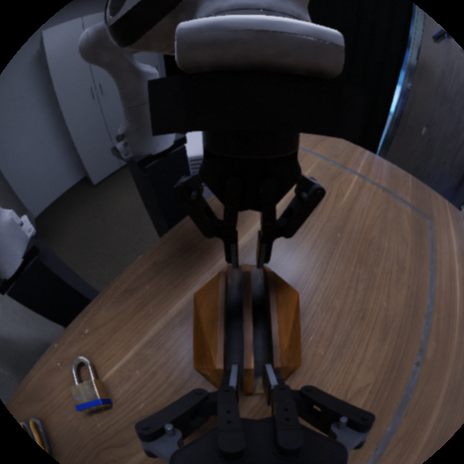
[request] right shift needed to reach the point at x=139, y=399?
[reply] No
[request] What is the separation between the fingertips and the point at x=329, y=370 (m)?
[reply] Approximately 0.120 m
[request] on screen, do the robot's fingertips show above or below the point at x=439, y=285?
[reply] Below
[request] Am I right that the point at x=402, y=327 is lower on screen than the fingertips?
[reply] No
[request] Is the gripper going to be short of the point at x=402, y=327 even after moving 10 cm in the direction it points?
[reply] No
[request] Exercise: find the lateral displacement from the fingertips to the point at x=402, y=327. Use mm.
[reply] Right 239 mm
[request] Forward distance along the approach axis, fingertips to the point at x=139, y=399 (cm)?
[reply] Approximately 3.1 cm
